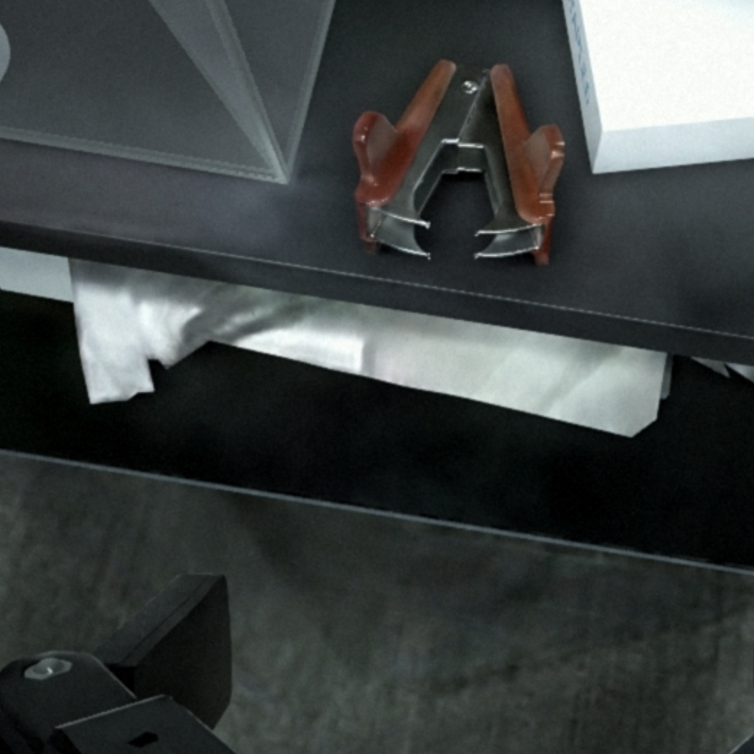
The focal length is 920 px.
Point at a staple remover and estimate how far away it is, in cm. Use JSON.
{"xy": [394, 174], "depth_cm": 20.6}
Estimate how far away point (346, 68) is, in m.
0.242
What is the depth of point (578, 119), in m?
0.240
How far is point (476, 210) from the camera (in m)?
0.232
